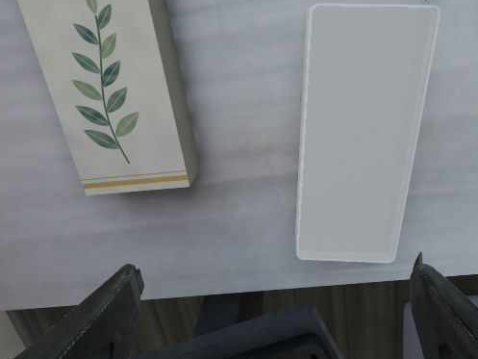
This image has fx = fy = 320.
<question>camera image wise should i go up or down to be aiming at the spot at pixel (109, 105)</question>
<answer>Up</answer>
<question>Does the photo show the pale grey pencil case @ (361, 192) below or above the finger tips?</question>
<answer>Above</answer>
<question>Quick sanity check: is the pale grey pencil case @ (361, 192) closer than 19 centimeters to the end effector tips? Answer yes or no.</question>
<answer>Yes</answer>
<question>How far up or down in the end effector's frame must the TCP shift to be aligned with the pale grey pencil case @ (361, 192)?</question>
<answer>4.5 centimeters down</answer>
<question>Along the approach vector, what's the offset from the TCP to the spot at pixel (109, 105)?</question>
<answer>10.2 centimeters</answer>
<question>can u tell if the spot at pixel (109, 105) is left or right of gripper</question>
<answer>Left</answer>
